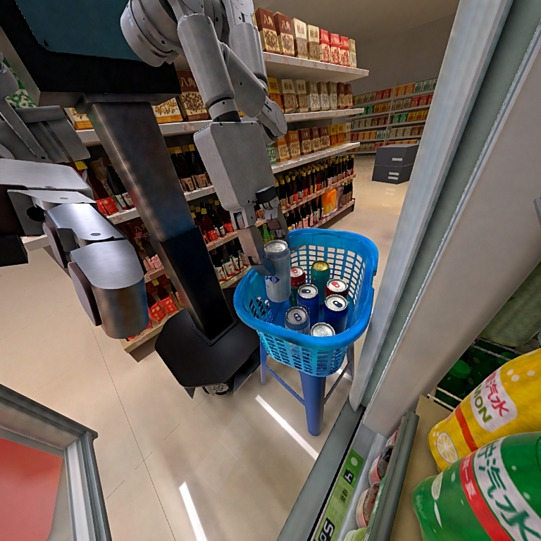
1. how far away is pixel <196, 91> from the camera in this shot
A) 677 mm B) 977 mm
B) 977 mm
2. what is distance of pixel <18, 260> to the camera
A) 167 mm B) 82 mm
A) 167 mm
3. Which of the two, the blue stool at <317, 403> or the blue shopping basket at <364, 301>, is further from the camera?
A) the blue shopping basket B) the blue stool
B) the blue stool
